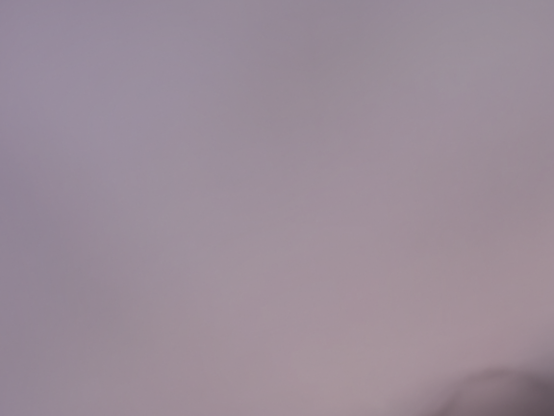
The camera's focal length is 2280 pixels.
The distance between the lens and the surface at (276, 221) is 1.30m.
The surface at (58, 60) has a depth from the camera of 1.18m.
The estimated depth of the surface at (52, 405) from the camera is 1.32m.
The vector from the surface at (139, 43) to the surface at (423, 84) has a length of 0.18m.
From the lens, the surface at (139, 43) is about 1.20m away.
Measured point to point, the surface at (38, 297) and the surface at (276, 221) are 0.14m apart.
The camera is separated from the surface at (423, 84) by 1.28m.
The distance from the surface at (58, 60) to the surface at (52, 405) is 0.23m.
